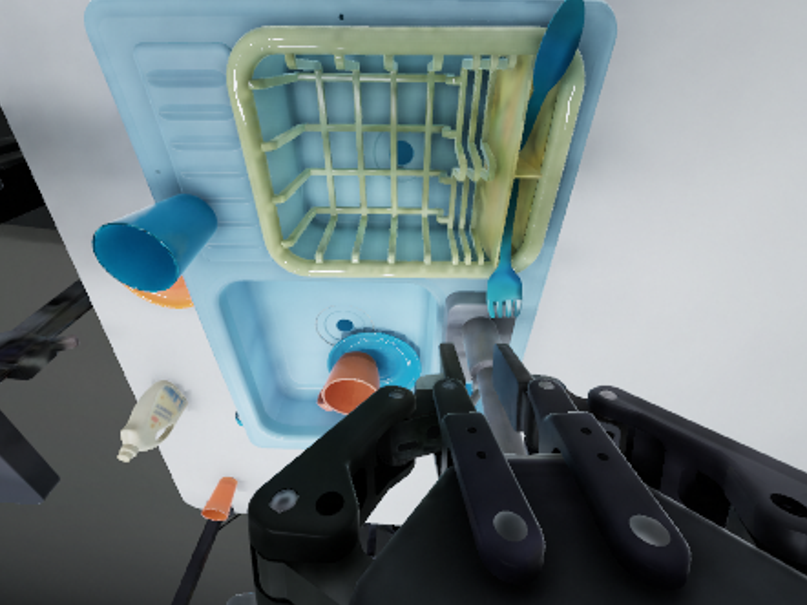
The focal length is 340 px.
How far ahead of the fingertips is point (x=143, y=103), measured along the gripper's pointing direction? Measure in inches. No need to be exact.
2in
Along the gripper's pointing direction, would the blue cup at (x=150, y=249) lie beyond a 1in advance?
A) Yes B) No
A) Yes
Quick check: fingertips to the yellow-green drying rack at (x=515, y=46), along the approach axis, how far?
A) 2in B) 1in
B) 1in
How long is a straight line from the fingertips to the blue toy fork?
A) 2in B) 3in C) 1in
B) 3in
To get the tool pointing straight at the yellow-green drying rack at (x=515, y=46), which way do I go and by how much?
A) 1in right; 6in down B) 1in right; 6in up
B) 1in right; 6in up
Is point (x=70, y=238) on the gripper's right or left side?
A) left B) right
A) left
